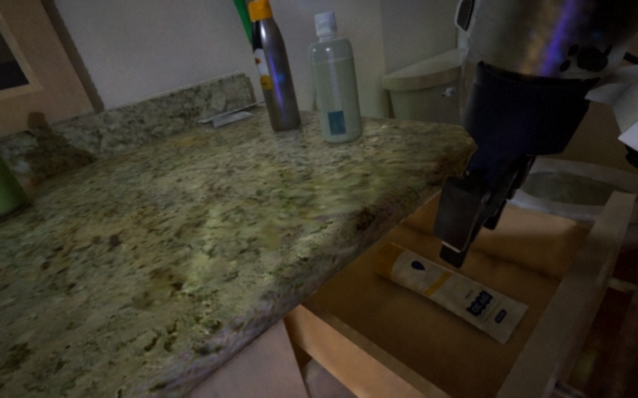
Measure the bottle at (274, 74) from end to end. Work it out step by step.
Real size ≈ 16.7 cm
Edges: (262, 20), (287, 130)
Size in the image = √((287 - 262)² + (130 - 20)²) = 113 px
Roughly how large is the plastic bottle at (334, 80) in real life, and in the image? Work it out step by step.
Real size ≈ 13.7 cm
Edges: (326, 33), (346, 141)
Size in the image = √((346 - 326)² + (141 - 33)²) = 110 px
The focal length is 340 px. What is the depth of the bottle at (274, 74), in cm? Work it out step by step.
Depth = focal length · real size / size in the image = 340 · 16.7 / 113 = 50.2 cm
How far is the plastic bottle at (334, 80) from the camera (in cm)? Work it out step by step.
Depth = focal length · real size / size in the image = 340 · 13.7 / 110 = 42.3 cm
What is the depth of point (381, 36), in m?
1.073
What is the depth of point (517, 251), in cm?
39.8
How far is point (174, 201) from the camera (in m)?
0.399
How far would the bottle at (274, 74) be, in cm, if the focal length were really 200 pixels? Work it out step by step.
Depth = focal length · real size / size in the image = 200 · 16.7 / 113 = 29.6 cm
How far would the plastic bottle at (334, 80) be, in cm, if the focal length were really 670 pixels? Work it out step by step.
Depth = focal length · real size / size in the image = 670 · 13.7 / 110 = 83.4 cm
